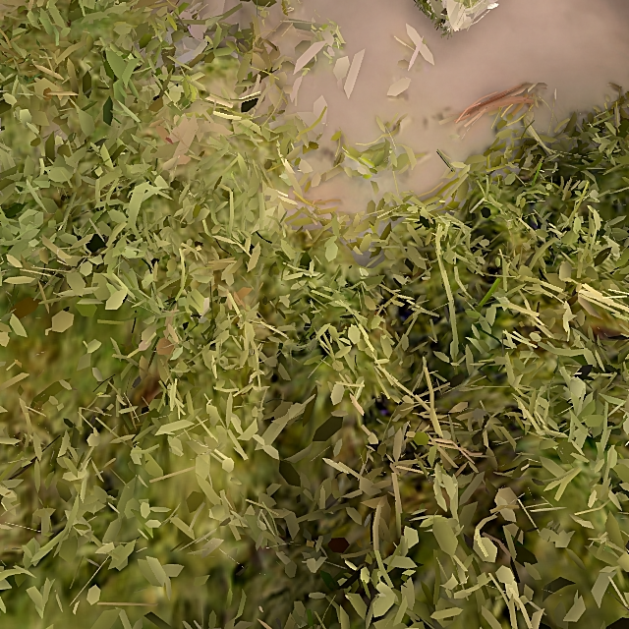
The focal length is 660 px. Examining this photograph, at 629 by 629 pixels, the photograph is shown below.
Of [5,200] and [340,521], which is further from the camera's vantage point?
[5,200]

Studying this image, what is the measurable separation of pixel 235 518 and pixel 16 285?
17.3 centimetres

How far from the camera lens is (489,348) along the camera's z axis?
356 mm

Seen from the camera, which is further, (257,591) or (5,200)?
(5,200)

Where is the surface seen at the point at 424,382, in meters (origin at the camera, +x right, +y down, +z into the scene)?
(0.061, 0.038, 0.371)

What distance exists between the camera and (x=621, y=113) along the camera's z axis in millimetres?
443

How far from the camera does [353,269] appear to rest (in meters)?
0.405

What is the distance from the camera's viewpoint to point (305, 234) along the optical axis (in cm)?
40.6

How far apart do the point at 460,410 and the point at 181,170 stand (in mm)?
217

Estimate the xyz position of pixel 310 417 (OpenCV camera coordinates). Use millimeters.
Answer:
(-2, 55, 357)

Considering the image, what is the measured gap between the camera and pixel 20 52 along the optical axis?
390 millimetres

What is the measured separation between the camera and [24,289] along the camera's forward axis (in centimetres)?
36.2

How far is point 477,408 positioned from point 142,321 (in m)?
0.182

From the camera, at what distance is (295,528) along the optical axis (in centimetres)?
33.8

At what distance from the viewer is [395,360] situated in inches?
14.53

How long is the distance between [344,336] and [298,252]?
0.212 feet

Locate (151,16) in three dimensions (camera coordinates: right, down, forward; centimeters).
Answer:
(-10.2, -18.7, 41.5)

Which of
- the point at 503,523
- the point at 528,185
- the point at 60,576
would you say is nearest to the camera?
the point at 503,523

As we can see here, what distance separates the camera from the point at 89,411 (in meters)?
0.365

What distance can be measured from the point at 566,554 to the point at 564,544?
0.014 metres

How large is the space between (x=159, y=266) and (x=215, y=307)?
39mm

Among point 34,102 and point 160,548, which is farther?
point 34,102

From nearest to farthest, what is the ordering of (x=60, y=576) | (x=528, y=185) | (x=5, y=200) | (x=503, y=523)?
(x=503, y=523) → (x=60, y=576) → (x=5, y=200) → (x=528, y=185)
